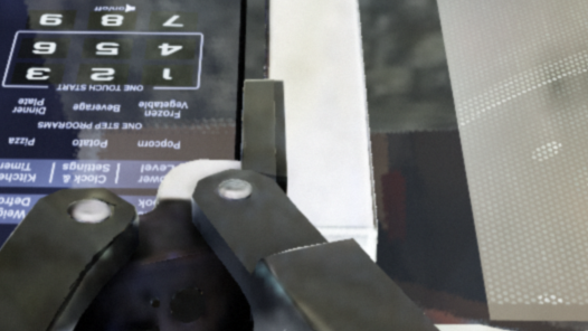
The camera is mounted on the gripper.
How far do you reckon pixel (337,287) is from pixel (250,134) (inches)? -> Around 1.9 inches, point to point.
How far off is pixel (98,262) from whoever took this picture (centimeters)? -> 10.6 centimeters.
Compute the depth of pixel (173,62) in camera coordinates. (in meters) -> It's 0.287 meters away.
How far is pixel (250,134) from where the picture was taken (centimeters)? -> Looks like 14.0 centimeters.
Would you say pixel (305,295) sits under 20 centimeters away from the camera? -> Yes.
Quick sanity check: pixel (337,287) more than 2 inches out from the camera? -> Yes.
